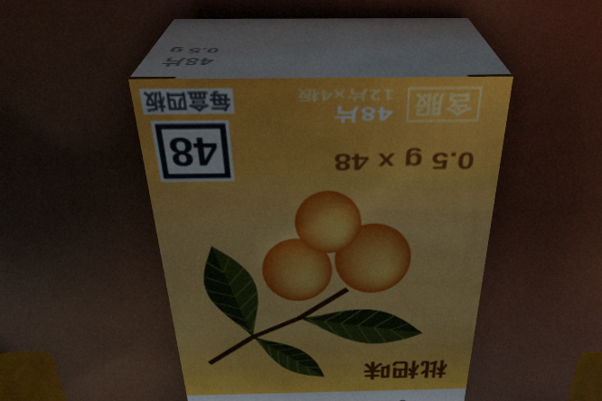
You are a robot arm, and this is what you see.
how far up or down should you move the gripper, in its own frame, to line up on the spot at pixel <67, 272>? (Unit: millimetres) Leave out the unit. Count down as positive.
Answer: 11
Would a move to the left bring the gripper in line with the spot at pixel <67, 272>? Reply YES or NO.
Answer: YES
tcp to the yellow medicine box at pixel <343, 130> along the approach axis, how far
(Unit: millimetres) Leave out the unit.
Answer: 10
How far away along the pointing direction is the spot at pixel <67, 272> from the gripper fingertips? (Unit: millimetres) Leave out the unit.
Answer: 42
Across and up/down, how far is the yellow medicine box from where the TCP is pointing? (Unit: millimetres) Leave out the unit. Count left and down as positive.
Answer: (-5, -37)
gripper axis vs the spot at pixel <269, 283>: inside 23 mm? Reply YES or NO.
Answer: YES
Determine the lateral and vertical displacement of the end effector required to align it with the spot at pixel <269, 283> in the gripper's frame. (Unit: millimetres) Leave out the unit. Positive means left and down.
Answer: (7, -10)
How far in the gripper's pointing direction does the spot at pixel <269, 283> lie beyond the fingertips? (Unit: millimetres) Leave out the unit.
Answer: 10
